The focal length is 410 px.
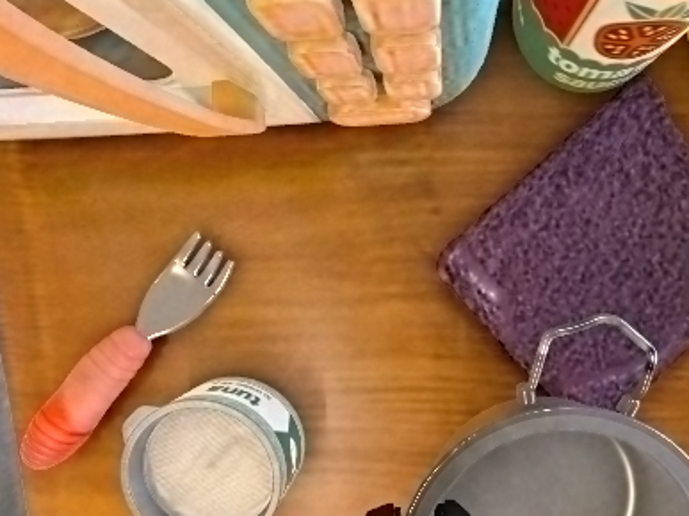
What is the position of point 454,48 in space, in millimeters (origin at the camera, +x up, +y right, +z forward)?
(57, 33, 114)

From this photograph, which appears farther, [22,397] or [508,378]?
[22,397]

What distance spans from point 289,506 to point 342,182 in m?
0.157

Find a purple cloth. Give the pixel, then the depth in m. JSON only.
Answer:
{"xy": [638, 260], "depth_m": 0.149}

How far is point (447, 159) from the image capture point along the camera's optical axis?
17.7 cm

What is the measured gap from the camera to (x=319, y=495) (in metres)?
0.197

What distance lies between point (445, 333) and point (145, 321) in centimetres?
13.3

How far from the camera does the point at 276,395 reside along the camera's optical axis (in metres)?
0.195

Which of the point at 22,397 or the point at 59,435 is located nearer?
the point at 59,435

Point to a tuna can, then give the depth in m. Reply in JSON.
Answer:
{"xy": [182, 488], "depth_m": 0.186}

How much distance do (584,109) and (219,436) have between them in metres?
0.207

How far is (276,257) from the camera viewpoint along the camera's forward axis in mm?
197

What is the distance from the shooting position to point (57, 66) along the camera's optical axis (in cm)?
9.3

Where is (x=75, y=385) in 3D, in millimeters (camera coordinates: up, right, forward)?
(-57, -107, 202)

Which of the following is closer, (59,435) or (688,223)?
(688,223)

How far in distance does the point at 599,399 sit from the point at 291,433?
0.137m

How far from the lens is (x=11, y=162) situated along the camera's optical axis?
225 millimetres

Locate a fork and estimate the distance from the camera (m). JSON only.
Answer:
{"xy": [91, 372], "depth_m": 0.200}

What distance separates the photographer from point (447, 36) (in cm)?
10.8

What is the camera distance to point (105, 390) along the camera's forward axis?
200mm
